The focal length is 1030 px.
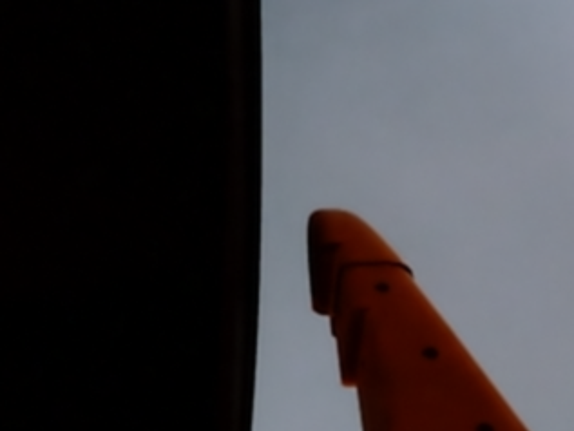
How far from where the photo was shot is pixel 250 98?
9.2 cm

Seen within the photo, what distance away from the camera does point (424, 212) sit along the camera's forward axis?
0.595ft

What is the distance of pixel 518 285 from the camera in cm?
19.7

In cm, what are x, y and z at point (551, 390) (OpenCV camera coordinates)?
(5.5, 3.6, 22.3)

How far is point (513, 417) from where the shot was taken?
0.332 ft

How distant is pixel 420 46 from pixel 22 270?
3.14 inches

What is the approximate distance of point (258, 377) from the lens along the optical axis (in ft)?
0.696

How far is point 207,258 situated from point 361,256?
0.070 metres

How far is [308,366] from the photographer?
0.692 feet

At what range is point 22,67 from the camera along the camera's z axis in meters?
0.149

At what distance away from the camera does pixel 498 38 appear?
0.156 metres

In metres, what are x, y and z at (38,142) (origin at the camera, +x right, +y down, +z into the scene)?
(-0.039, -0.012, 0.159)

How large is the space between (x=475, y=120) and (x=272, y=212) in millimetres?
37

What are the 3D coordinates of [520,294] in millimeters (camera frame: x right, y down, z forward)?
(44, 15, 199)

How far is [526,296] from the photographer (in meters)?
0.200
